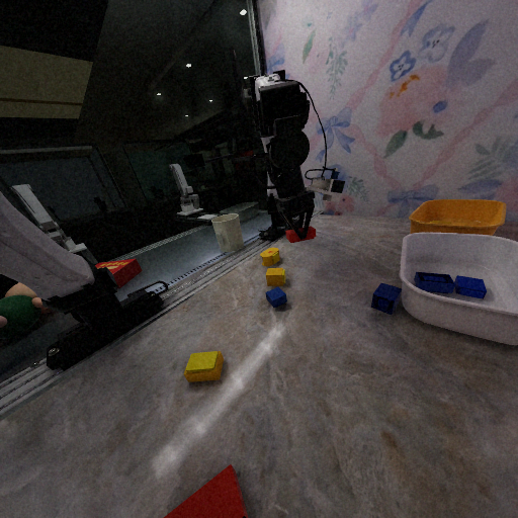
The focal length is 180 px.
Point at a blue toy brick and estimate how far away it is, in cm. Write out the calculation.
Pixel: (387, 298)
Opposite edges: (381, 311), (390, 285)
Span in the image = √((390 - 381)² + (311 - 285)²) = 28 px
Real span ≈ 4.8 cm
Depth = focal length · real span / span in the image = 180 · 4.8 / 28 = 30.9 cm
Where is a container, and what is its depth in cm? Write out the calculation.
Pixel: (227, 234)
Opposite edges: (216, 235), (241, 230)
Span in the image = √((241 - 216)² + (235 - 230)²) = 25 px
Real span ≈ 9.0 cm
Depth = focal length · real span / span in the image = 180 · 9.0 / 25 = 64.8 cm
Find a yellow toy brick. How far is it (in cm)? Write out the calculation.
Pixel: (200, 363)
Opposite edges: (186, 367), (222, 365)
Span in the image = √((222 - 186)² + (367 - 365)²) = 36 px
Real span ≈ 5.1 cm
Depth = focal length · real span / span in the image = 180 · 5.1 / 36 = 25.5 cm
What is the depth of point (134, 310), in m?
0.410
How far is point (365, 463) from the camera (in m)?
0.170
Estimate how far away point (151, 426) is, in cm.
22.5
